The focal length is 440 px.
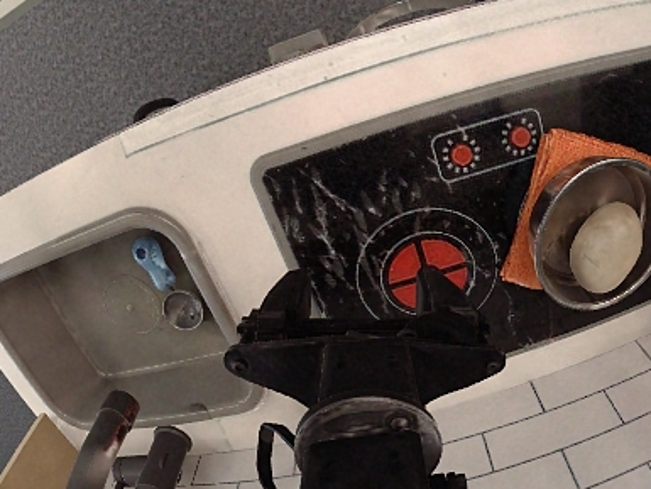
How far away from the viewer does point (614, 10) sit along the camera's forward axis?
0.652 ft

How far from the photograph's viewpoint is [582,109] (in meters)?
0.22

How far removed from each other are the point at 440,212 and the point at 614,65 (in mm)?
143

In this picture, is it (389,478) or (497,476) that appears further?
(497,476)

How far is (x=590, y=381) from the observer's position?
0.29 metres

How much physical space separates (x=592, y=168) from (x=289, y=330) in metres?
0.18

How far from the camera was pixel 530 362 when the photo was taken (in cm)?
31.0

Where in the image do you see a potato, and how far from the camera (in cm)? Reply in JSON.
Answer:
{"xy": [614, 258], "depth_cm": 21.7}

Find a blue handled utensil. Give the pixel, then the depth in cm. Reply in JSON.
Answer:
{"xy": [185, 312], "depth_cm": 37.4}

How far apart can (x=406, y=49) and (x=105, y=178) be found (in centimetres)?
20.1

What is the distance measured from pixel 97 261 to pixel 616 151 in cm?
41.4

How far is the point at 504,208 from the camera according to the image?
25.3 centimetres

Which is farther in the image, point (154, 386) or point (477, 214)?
point (154, 386)

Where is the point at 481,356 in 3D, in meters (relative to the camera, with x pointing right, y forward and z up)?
(0.055, 0.149, -0.041)

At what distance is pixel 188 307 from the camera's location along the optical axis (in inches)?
14.73

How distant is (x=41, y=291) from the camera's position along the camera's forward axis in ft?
1.23

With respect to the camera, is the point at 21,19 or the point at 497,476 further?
the point at 21,19

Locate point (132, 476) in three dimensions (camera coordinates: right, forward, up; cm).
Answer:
(-16.6, 32.2, -19.9)

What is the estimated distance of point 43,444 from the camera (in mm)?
353
